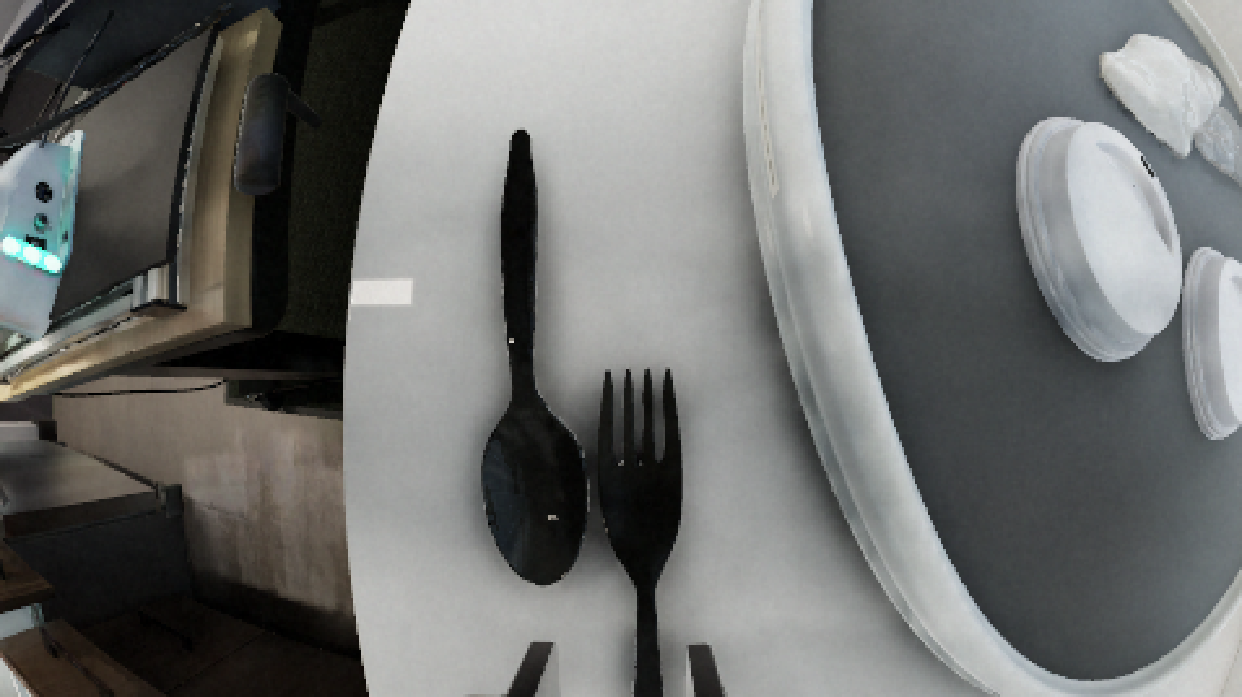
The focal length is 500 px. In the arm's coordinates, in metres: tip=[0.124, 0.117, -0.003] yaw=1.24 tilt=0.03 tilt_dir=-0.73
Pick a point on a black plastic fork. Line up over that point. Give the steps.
Black plastic fork: pixel (640, 544)
Spot straight below the gripper: (618, 641)
Gap right in the image ≈ 0.007 m
Gap up in the image ≈ 0.036 m
Image right, in the arm's axes = (cos(yaw), sin(yaw)) = (cos(1.24), sin(1.24)) = (0.325, 0.946)
Image up, in the arm's axes = (-sin(yaw), cos(yaw)) = (-0.946, 0.325)
Move = gap right × image right + gap up × image up = 0.007 × (0.325, 0.946) + 0.036 × (-0.946, 0.325) = (-0.032, 0.018) m
Goal = tip + move = (0.124, 0.117) + (-0.032, 0.018) = (0.092, 0.135) m
Distance to move = √((-0.032)² + 0.018²) = 0.037 m
Lined up to begin with (within 0.02 m)? 0.037 ≥ 0.02, so no
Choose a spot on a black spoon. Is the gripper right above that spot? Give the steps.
Black spoon: pixel (544, 521)
Spot straight below the gripper: (618, 641)
Gap right in the image ≈ -0.022 m
Gap up in the image ≈ 0.041 m
Image right, in the arm's axes = (cos(yaw), sin(yaw)) = (cos(1.24), sin(1.24)) = (0.325, 0.946)
Image up, in the arm's axes = (-sin(yaw), cos(yaw)) = (-0.946, 0.325)
Move = gap right × image right + gap up × image up = -0.022 × (0.325, 0.946) + 0.041 × (-0.946, 0.325) = (-0.046, -0.007) m
Goal = tip + move = (0.124, 0.117) + (-0.046, -0.007) = (0.078, 0.110) m
Distance to move = √((-0.046)² + (-0.007)²) = 0.047 m
Lined up (within 0.02 m)? 0.047 ≥ 0.02, so no
